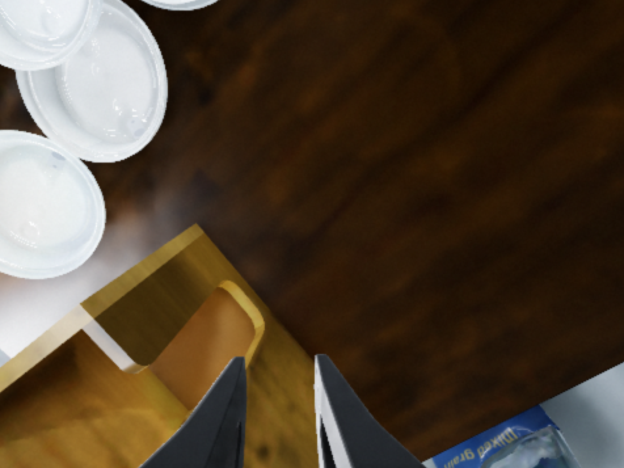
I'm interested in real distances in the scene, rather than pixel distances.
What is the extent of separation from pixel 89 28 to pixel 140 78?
3.8 cm

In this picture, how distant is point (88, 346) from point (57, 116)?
0.152 m

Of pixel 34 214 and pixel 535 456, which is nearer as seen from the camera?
pixel 34 214

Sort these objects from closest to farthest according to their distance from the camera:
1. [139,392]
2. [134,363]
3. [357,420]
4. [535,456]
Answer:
1. [357,420]
2. [134,363]
3. [139,392]
4. [535,456]

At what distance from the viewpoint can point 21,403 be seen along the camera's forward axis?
0.206 meters

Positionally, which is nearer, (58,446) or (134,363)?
(134,363)

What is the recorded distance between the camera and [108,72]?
22.0 centimetres

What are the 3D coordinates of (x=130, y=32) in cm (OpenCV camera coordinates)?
(-10.4, -11.5, 21.3)

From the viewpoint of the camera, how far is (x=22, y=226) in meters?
0.240

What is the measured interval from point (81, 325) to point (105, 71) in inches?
6.01

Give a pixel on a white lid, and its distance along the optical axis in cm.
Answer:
(11,213), 23.6 cm

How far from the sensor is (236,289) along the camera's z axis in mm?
244

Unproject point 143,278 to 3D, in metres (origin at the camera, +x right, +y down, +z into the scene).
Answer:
(-0.082, 0.022, 0.181)

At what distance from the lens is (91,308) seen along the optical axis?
14.9 centimetres

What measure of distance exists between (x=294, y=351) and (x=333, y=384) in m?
0.176

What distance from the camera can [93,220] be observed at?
0.247 m

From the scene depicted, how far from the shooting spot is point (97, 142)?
23.4 cm

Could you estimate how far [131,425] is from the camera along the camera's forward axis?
0.818 ft
